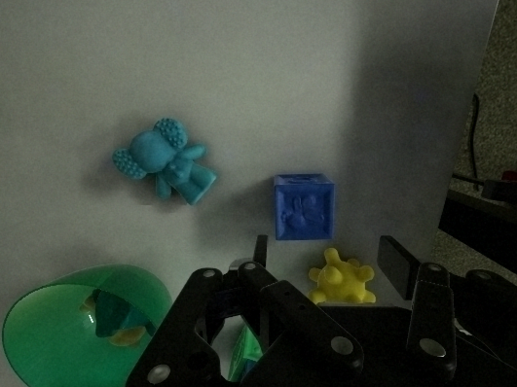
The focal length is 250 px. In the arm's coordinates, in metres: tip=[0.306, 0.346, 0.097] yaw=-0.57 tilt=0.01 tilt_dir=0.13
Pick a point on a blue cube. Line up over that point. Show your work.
Blue cube: at (313, 192)
Spot straight below the gripper: (308, 214)
Error right in the image ≈ 0.003 m
Error up in the image ≈ 0.021 m
Image right, in the arm's axes = (cos(yaw), sin(yaw)) = (cos(-0.57), sin(-0.57)) = (0.842, -0.540)
Image up, in the arm's axes = (-sin(yaw), cos(yaw)) = (0.540, 0.842)
Move = error right × image right + error up × image up = 0.003 × (0.842, -0.540) + 0.021 × (0.540, 0.842) = (0.014, 0.016) m
Target = tip + move = (0.306, 0.346) + (0.014, 0.016) = (0.320, 0.362) m
Length of the move = √(0.014² + 0.016²) = 0.021 m
Already lined up (within 0.02 m)? 0.021 ≥ 0.02, so no
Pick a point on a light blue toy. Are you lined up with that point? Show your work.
Light blue toy: at (169, 142)
Spot straight below the gripper: (308, 214)
Error right in the image ≈ -0.129 m
Error up in the image ≈ 0.062 m
Image right, in the arm's axes = (cos(yaw), sin(yaw)) = (cos(-0.57), sin(-0.57)) = (0.842, -0.540)
Image up, in the arm's axes = (-sin(yaw), cos(yaw)) = (0.540, 0.842)
Move = error right × image right + error up × image up = -0.129 × (0.842, -0.540) + 0.062 × (0.540, 0.842) = (-0.075, 0.122) m
Target = tip + move = (0.306, 0.346) + (-0.075, 0.122) = (0.231, 0.468) m
Length of the move = √((-0.075)² + 0.122²) = 0.143 m
Lined up (within 0.02 m)? 0.143 ≥ 0.02, so no
